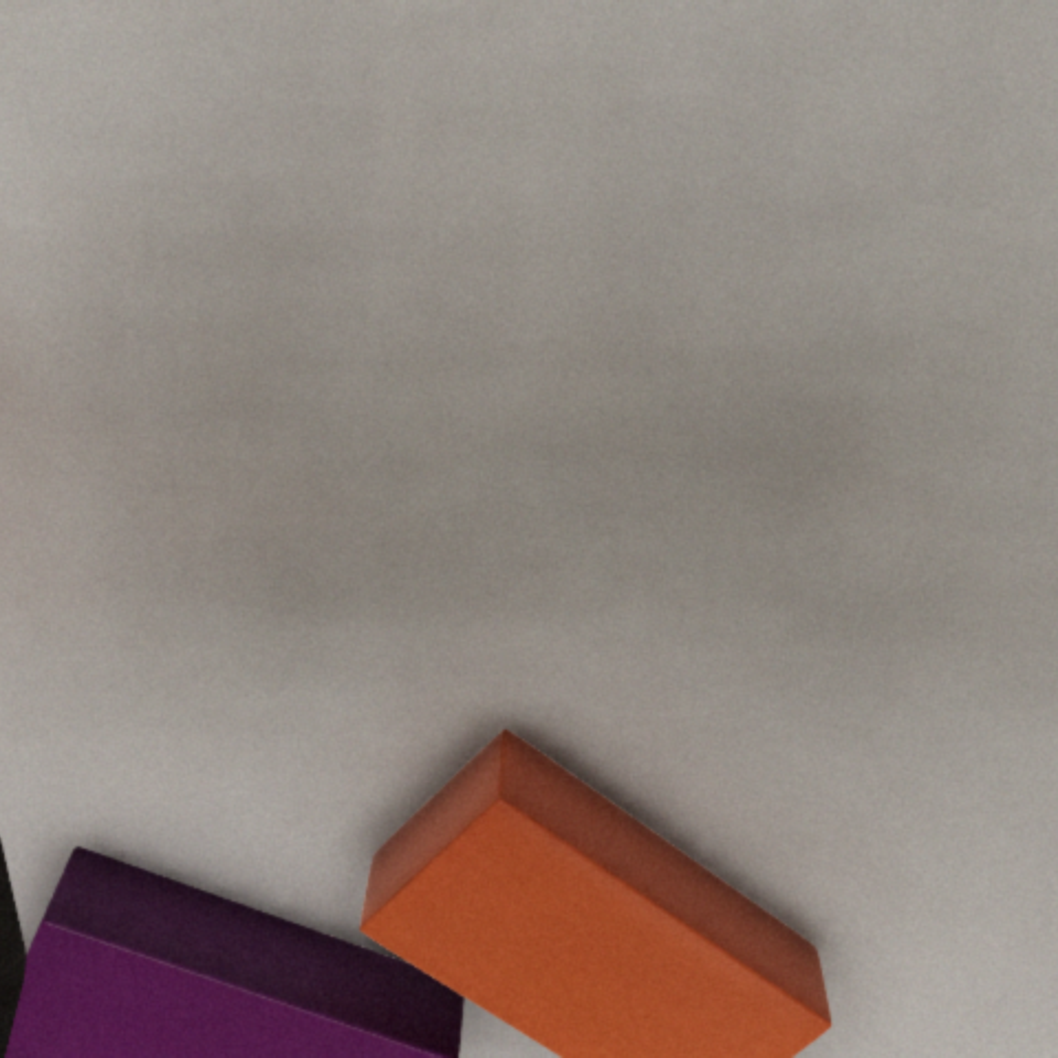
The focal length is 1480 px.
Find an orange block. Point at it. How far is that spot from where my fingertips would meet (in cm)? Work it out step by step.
Where the fingertips would meet: at (565, 890), depth ≈ 11.6 cm
Orange block: at (552, 940), depth ≈ 18.9 cm
Forward = object depth - fingertip depth = 18.9 - 11.6 = 7.3 cm
Right of the fingertips ≈ -0.3 cm
Down from the fingertips ≈ 2.4 cm
Straight-line distance = √(forward² + right² + down²) = √(7.3² + (-0.3)² + 2.4²) = 7.7 cm
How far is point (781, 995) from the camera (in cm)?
19.4
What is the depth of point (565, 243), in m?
0.162
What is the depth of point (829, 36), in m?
0.152
